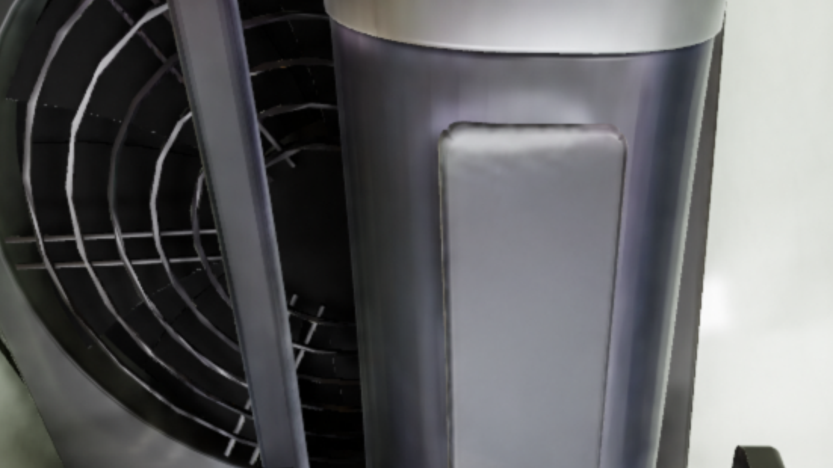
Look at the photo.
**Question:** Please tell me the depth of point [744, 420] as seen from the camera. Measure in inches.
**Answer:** 7.2 inches

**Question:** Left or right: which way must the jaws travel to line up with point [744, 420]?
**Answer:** right

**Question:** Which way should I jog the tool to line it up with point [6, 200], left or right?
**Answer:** left

